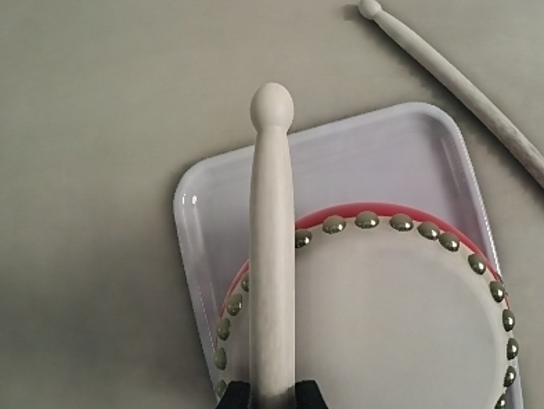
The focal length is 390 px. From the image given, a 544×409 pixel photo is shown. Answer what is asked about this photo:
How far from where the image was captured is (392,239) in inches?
5.27

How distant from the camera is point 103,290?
0.277m

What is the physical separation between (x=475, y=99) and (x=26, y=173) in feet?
1.220

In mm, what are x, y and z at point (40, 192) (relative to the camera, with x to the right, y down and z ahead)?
(-205, -7, 301)

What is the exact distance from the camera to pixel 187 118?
0.908 feet

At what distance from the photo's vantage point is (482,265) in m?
0.128

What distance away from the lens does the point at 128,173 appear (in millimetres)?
283

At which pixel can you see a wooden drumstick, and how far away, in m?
[269, 198], 0.118 m

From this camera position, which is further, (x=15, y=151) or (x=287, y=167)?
(x=15, y=151)

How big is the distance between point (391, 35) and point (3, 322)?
0.417 m

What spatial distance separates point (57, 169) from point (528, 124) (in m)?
0.373

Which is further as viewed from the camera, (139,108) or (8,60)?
(8,60)

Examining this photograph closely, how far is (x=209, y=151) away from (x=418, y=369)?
0.655 feet

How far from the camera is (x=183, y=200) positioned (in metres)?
0.256

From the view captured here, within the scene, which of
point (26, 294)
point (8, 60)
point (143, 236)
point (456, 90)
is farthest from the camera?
point (8, 60)

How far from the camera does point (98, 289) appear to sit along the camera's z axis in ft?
0.913

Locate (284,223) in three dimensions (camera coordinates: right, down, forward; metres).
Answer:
(0.004, 0.006, 0.119)

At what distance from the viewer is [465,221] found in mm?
222
